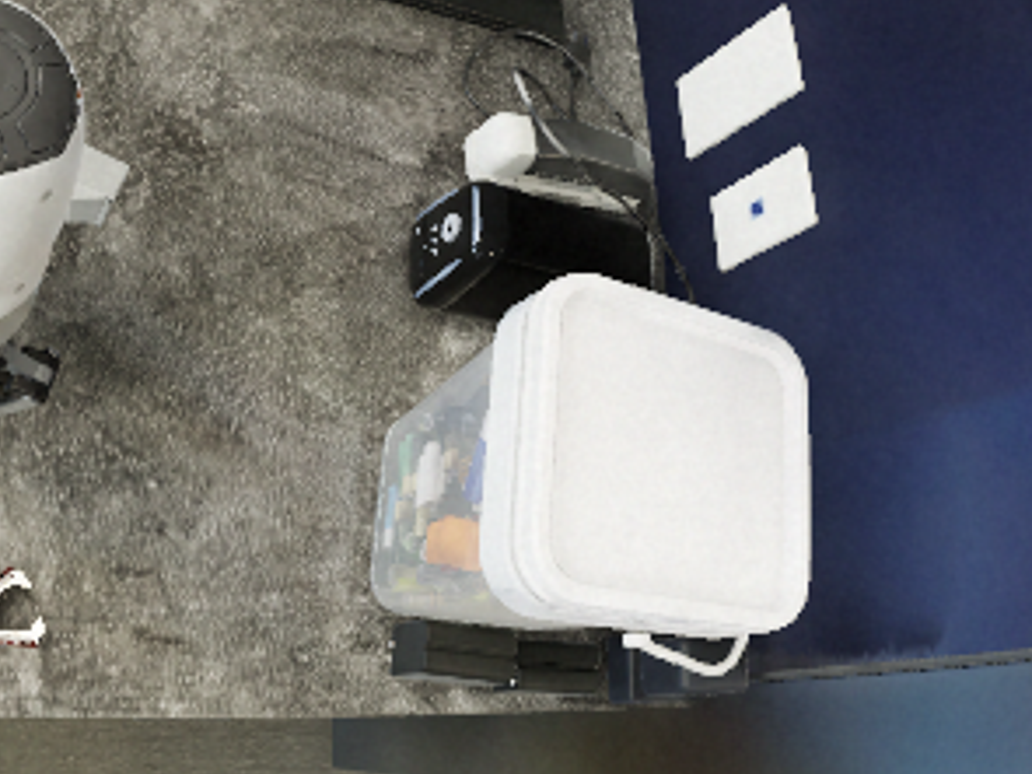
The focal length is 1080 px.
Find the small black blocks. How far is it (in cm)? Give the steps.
Position in the image: (439, 642)
Edges: (388, 645), (517, 660)
Size in the image = √((517 − 388)² + (660 − 645)²) = 130 px
Actual size ≈ 9.1 cm
Distance = focal length × actual size / size in the image = 1080 × 9.1 / 130 = 75.6 cm
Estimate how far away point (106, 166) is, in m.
0.51
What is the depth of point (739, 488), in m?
0.62
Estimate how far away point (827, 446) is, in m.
0.75
